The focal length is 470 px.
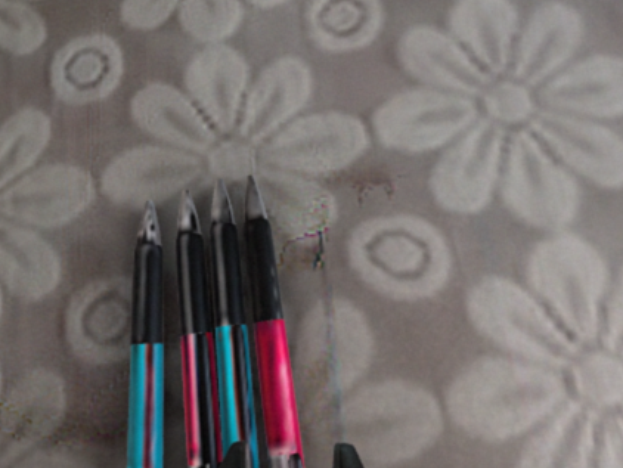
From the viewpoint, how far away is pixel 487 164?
167 mm

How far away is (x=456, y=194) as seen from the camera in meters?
0.17

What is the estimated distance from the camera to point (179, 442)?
147 mm

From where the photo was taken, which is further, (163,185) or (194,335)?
(163,185)

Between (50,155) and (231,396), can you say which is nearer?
(231,396)

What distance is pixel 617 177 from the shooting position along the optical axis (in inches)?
6.46

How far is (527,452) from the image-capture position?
0.469 ft

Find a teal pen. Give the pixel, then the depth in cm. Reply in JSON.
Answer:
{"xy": [139, 409], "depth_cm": 14.0}

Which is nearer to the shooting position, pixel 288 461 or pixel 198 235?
pixel 288 461

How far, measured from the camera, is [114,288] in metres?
0.16

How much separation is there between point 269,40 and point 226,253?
3.43 inches

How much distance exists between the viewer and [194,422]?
0.455 ft

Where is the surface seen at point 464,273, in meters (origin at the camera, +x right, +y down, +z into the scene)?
(0.051, 0.013, 0.157)

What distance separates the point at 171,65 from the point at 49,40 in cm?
5.2

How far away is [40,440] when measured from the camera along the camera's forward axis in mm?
148

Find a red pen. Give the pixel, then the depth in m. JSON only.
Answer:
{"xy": [205, 451], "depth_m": 0.137}

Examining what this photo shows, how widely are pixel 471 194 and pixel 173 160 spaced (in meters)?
0.11

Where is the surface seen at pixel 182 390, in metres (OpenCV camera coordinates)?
(-0.042, 0.051, 0.151)

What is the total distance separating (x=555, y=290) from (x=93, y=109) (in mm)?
177
